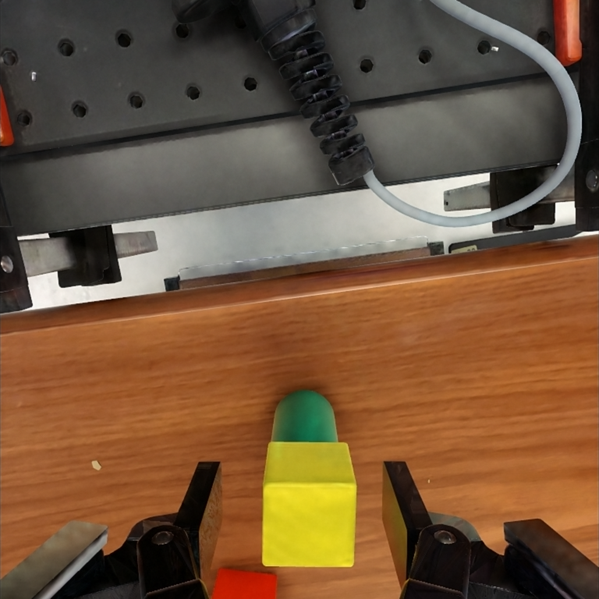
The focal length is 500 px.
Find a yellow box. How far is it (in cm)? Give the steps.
Pixel: (322, 497)
Opposite edges: (308, 566), (310, 442)
Span in the image = sqrt((310 - 308)^2 + (566 - 442)^2) = 124 px
Actual span: about 3.9 cm
Depth = focal length * actual span / span in the image = 500 * 3.9 / 124 = 15.7 cm
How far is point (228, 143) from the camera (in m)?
0.23
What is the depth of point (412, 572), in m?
0.11
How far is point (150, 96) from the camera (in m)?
0.22
